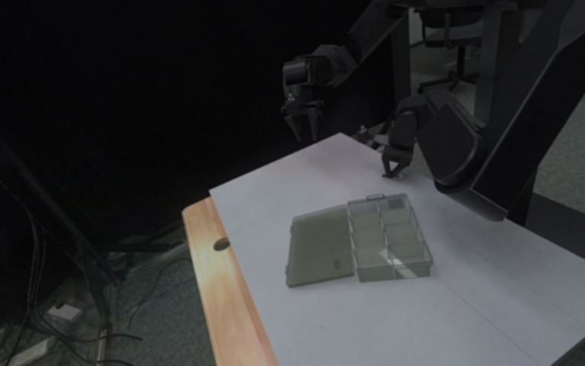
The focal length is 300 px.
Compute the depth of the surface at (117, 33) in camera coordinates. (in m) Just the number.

1.29

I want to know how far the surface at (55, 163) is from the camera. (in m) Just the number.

1.43

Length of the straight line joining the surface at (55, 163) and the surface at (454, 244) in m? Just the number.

1.68

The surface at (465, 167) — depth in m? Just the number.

0.39

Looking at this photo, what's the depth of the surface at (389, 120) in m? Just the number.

1.99

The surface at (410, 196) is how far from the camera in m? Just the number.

0.71

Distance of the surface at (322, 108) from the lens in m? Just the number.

1.94

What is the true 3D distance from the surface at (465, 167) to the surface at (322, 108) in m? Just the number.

1.61

